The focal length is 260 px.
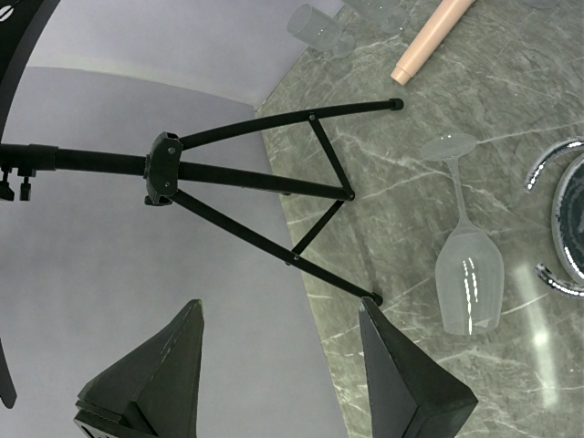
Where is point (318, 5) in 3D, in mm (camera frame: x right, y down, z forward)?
(62, -493, 462)

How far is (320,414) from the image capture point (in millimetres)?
364

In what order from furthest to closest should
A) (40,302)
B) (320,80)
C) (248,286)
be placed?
1. (320,80)
2. (248,286)
3. (40,302)

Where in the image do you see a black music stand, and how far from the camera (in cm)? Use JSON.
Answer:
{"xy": [27, 159], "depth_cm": 13.7}

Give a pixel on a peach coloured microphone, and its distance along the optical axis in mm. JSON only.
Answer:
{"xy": [409, 64], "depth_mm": 291}

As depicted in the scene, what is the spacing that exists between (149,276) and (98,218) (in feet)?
0.392

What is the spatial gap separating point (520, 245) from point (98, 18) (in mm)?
781

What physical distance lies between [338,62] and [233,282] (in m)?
0.440

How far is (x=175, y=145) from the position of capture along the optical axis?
0.700ft

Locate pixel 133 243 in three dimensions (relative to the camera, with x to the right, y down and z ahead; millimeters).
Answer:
(-233, 36, 337)

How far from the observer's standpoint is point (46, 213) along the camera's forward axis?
26.4 centimetres

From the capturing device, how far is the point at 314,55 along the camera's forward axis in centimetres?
48.6

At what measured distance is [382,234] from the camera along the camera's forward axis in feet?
1.173

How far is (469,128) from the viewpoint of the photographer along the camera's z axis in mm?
257

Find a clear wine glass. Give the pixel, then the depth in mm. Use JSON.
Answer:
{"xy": [463, 281], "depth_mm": 199}

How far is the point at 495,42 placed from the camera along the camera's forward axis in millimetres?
209

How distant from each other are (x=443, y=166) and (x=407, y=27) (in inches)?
9.46

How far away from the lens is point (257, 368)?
13.97 inches

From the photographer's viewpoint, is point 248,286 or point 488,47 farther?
point 248,286

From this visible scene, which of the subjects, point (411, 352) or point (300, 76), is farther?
point (300, 76)
